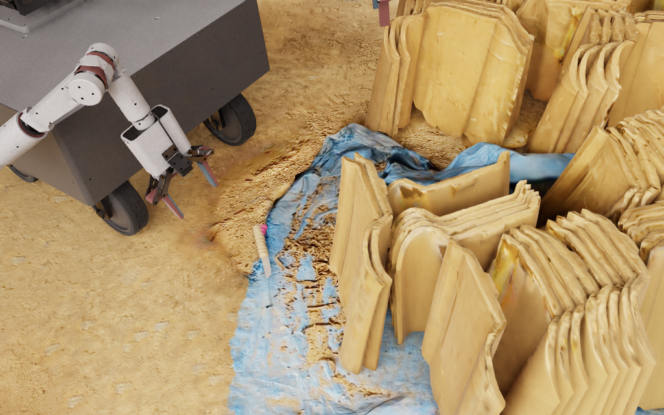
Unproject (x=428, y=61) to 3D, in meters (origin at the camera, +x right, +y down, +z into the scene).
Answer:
(0.232, -0.348, 1.548)

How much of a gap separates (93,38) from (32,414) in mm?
751

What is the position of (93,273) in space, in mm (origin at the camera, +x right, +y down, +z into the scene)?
(-516, 142, 1398)

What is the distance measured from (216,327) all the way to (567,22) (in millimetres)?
1023

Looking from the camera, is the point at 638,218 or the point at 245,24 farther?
the point at 245,24

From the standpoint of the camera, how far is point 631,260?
86.6 centimetres

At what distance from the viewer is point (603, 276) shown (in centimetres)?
87.4

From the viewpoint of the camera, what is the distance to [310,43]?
2044 mm

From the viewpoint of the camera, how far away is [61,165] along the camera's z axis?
1.21m

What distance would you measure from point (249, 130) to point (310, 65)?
17.00 inches

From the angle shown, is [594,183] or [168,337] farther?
[168,337]

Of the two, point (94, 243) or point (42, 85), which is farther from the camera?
point (94, 243)

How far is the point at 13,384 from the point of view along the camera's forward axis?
1.23m

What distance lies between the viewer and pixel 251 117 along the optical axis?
158.5cm

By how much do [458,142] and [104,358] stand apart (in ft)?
3.13

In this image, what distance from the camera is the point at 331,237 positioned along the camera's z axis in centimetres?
141.6

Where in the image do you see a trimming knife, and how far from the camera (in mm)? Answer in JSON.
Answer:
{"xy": [257, 228], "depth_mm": 1432}

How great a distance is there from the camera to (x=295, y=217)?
1.47m

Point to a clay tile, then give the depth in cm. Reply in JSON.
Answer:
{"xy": [363, 202], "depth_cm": 105.5}
